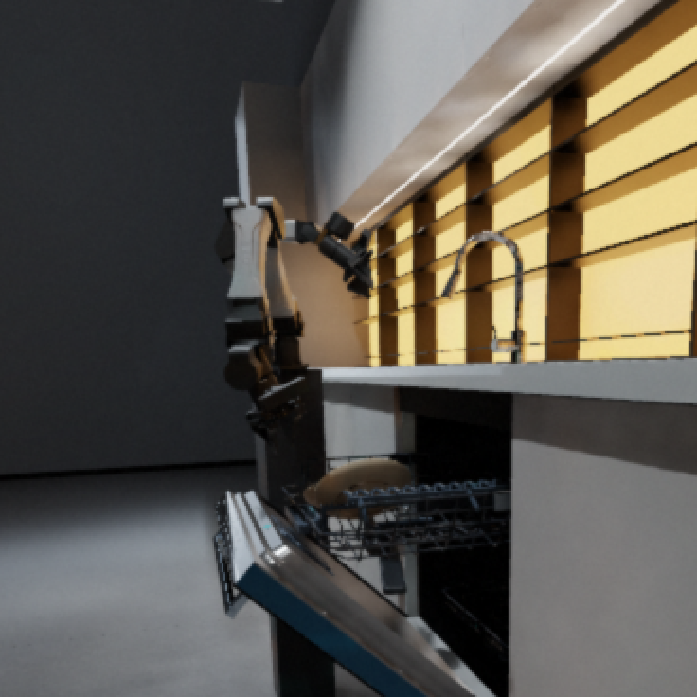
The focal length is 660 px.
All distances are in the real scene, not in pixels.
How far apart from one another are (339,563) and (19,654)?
1192 mm

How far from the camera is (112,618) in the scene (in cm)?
222.1

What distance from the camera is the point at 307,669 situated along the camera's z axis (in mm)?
1521

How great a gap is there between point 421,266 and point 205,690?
2.035m

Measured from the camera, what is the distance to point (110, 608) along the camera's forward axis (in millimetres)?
2319

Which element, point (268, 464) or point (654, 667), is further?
point (268, 464)

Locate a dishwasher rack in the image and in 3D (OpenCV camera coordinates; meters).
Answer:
[385, 536], at (0.069, 0.360, 1.201)

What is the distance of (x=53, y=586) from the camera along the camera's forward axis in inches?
103.16

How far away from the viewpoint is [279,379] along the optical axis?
154.2 cm

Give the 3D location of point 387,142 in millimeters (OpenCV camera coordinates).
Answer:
(153, -710, 2653)

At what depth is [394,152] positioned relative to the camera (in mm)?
2602

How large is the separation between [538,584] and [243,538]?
462 mm

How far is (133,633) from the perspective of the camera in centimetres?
207.2

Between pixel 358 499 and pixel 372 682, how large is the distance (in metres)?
0.278

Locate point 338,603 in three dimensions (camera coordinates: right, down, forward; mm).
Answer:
(-17, 383, 936)

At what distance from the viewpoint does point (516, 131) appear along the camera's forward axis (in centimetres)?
229.3
